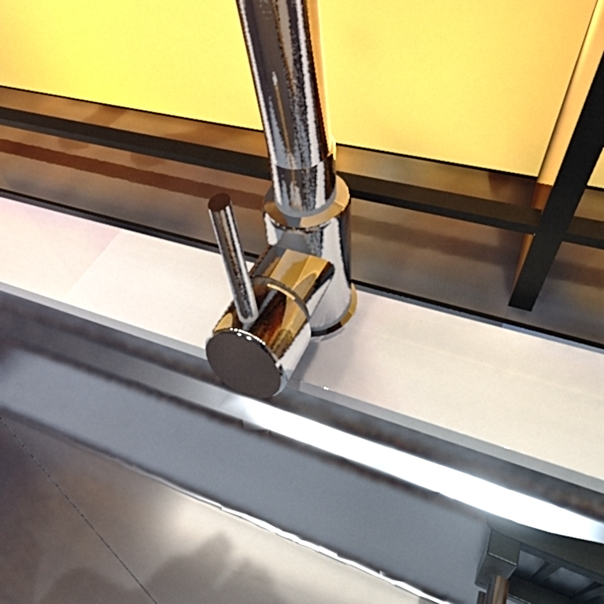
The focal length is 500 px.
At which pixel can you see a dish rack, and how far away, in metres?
(591, 557), 0.241 metres

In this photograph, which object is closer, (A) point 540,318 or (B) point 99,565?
(A) point 540,318

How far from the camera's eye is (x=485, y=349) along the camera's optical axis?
276 mm

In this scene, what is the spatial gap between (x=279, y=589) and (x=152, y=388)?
219mm

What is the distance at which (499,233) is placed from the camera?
12.84 inches

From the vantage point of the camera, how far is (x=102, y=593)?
428 millimetres

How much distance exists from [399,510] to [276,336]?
0.499 feet

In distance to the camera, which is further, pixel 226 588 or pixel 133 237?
pixel 226 588

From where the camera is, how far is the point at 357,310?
0.984ft

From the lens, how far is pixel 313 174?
211 millimetres

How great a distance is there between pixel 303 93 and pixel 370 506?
24.6 centimetres

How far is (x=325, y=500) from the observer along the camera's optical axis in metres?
0.34

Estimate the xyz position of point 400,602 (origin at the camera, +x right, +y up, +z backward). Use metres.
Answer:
(0.079, -0.240, -0.402)

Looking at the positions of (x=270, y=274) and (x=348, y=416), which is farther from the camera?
(x=348, y=416)

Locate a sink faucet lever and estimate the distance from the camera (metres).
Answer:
(269, 318), 0.217 metres

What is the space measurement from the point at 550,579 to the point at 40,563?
0.41 m

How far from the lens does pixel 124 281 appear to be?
1.090 feet

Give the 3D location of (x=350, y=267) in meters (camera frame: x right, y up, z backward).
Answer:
(0.026, 0.019, -0.270)

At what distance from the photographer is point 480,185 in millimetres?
356

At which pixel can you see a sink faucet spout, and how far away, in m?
[285, 37], 0.163 m
